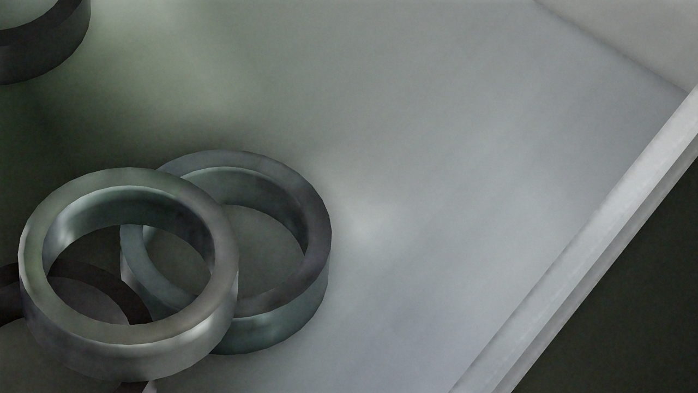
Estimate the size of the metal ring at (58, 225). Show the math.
Physical size ≈ 5.2 cm
Edge pixels: (19, 282), (238, 267)
Size in the image = √((238 − 19)² + (282 − 267)²) = 220 px
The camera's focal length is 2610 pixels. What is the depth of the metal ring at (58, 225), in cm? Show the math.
Depth = focal length × physical size / size in the image = 2610 × 5.2 / 220 = 61.7 cm
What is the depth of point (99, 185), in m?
0.635
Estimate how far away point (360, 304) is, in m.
0.657
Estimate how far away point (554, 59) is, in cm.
71.1
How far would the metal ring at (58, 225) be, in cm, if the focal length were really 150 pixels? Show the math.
Depth = focal length × physical size / size in the image = 150 × 5.2 / 220 = 3.5 cm
